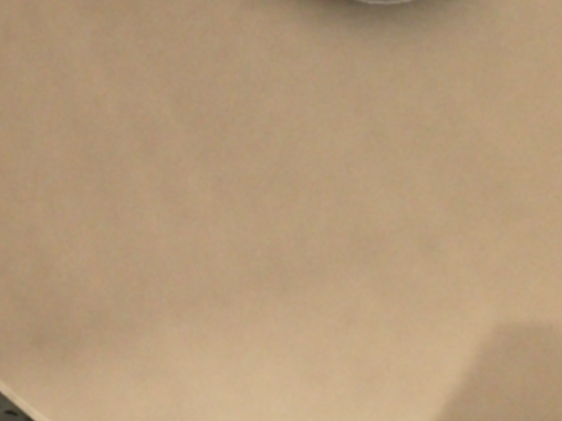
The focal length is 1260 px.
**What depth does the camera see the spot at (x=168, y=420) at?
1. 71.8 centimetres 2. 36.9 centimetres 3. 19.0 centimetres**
3

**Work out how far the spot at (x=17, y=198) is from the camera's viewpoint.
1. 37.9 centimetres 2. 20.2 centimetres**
2

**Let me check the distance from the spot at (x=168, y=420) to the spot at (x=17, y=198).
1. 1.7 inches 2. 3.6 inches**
1

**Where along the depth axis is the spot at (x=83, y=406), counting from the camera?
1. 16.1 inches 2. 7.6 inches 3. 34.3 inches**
2

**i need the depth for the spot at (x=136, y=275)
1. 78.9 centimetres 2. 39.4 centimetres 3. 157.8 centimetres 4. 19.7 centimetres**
4

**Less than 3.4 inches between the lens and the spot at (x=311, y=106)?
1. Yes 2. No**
2

